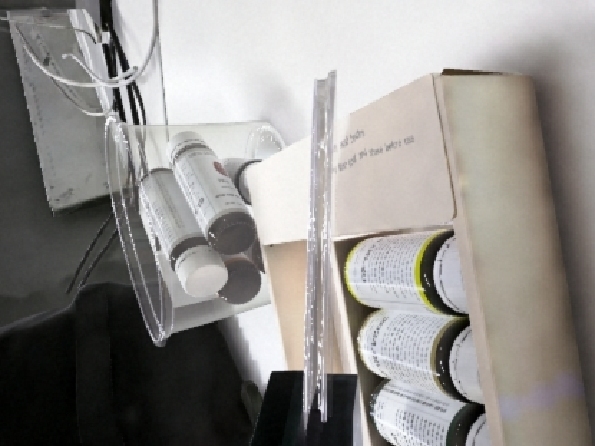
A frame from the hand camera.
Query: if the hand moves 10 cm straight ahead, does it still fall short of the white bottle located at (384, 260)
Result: No.
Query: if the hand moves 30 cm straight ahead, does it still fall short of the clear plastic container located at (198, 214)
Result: No.
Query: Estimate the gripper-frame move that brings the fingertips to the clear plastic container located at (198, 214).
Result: The gripper should go 7.1 cm left, 3.4 cm down and 18.4 cm forward.
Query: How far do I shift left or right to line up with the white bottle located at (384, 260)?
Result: About 1.3 cm right, I think.
